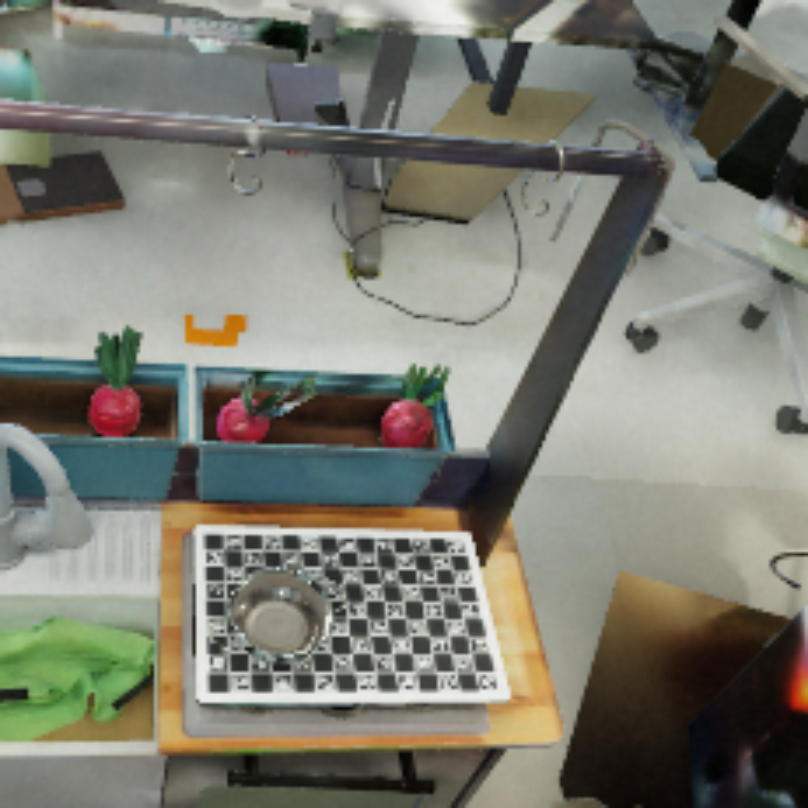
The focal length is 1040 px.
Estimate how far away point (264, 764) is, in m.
1.066
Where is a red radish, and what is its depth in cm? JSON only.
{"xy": [124, 417], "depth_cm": 100.8}
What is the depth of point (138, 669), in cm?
109.0
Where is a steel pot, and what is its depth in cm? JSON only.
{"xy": [281, 617], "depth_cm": 101.7}
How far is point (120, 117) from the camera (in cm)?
74.1
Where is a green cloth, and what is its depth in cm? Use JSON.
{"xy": [33, 669], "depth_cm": 106.2}
